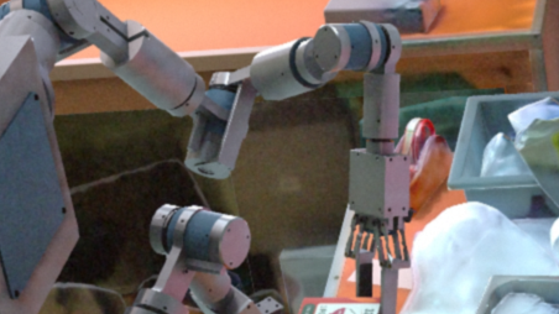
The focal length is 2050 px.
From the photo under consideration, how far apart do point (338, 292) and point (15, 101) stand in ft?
2.598

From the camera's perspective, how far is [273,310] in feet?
8.251

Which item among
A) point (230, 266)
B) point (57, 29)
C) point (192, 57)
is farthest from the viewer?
point (192, 57)

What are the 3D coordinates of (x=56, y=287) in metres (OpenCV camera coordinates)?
(-0.466, 0.272, 4.285)

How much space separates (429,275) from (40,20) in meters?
0.682

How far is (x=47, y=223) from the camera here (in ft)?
7.936

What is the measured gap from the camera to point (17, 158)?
2339 millimetres

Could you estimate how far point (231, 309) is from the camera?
244.2 centimetres

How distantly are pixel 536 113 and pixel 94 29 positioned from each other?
0.794 meters

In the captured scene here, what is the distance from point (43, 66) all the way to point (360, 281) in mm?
523

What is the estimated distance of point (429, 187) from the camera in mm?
3187

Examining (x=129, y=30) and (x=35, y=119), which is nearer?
(x=35, y=119)

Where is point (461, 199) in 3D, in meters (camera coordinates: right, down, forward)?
(0.282, 0.066, 3.171)

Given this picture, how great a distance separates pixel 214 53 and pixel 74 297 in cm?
73.1

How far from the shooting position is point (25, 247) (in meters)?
2.348

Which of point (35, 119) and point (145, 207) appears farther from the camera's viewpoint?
point (145, 207)

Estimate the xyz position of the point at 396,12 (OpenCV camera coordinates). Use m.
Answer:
(0.213, -0.262, 3.739)

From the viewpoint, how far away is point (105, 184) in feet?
14.246

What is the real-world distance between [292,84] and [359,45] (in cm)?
15.9

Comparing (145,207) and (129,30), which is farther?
(145,207)

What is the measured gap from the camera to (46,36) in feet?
8.478

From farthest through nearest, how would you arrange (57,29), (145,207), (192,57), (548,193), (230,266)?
(145,207)
(192,57)
(548,193)
(57,29)
(230,266)

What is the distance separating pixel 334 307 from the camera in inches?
107.09
